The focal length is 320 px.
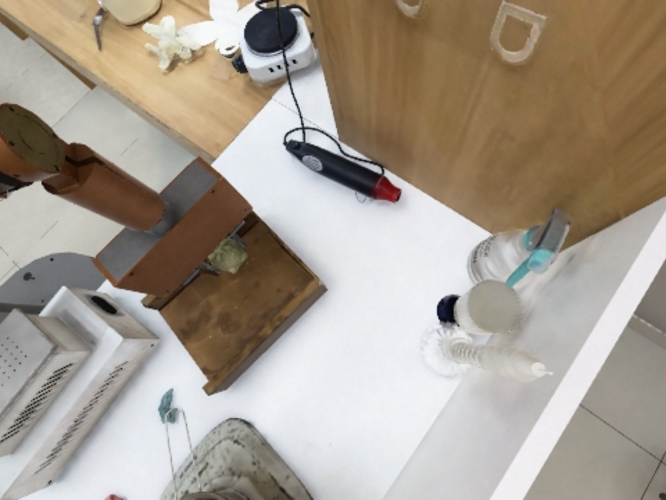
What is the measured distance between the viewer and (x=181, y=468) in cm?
48.6

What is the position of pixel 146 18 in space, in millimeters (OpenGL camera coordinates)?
(-452, 564, -799)

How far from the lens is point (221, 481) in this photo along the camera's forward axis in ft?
1.508

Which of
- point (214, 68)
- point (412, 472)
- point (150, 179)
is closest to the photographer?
point (412, 472)

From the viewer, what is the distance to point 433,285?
509 millimetres

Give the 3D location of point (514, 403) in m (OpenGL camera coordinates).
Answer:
(0.159, -0.134, -0.272)

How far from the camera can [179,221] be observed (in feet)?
1.111

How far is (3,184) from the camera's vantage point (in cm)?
21.3

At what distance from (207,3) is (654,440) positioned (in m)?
1.834

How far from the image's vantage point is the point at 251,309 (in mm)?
513

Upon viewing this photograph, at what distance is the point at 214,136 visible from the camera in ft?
2.193

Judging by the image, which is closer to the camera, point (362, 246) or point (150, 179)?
point (362, 246)

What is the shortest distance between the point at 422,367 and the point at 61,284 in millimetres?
1255

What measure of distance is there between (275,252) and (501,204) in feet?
1.147

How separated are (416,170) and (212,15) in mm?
652

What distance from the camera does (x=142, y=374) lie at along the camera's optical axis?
1.799ft

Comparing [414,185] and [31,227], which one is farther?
[31,227]
